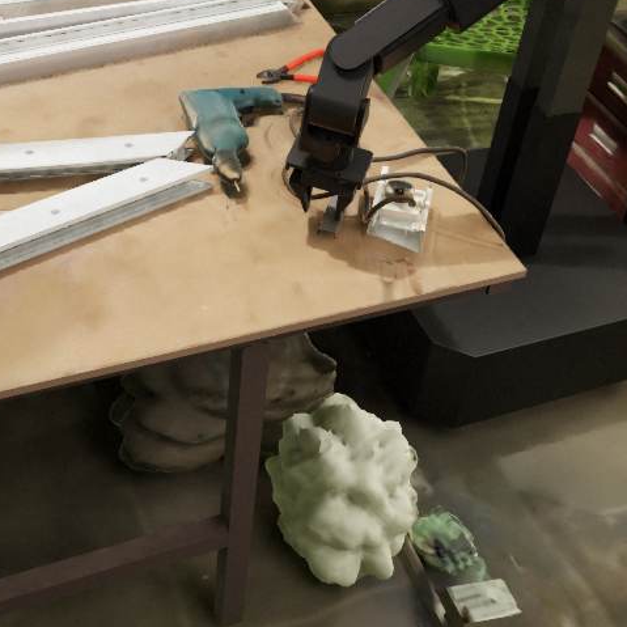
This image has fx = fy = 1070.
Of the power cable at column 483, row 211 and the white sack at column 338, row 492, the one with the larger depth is the white sack.
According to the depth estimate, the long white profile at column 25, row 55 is 1.62 m from the camera.
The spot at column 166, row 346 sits 1.27 m from the camera.
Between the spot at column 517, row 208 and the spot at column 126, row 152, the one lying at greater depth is the spot at column 517, row 208.
